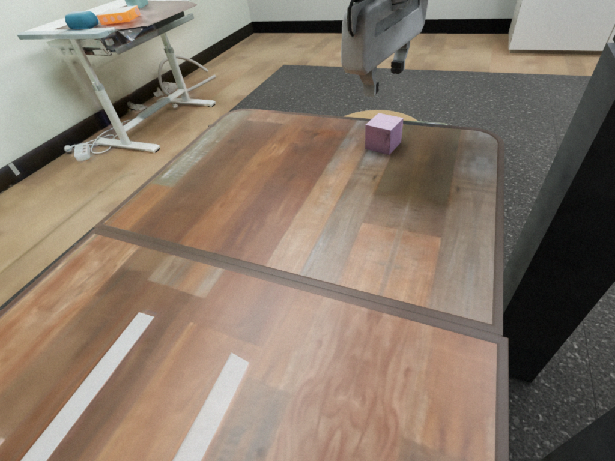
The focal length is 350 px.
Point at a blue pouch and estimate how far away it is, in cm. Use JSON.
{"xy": [80, 23], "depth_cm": 165.9}
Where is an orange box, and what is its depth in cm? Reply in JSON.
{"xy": [113, 15], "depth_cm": 168.0}
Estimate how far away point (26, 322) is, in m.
0.44
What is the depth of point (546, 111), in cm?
200.6
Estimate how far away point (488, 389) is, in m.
0.33
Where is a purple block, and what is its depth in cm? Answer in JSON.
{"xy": [376, 138], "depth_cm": 61.7}
